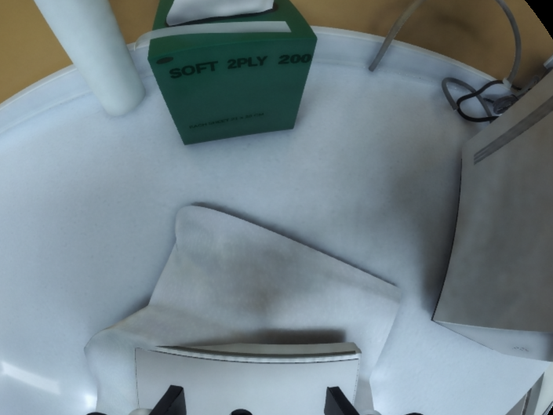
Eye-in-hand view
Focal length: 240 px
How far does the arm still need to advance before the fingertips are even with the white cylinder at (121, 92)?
Approximately 2.3 inches
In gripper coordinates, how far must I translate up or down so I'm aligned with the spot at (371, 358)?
0.5 inches down
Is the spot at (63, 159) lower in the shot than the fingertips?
No
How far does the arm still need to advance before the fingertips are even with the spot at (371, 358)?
Approximately 2.3 inches
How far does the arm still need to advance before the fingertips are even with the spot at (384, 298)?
Approximately 2.2 inches
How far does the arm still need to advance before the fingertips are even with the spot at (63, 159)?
Approximately 3.3 inches
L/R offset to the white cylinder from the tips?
5.8 inches left
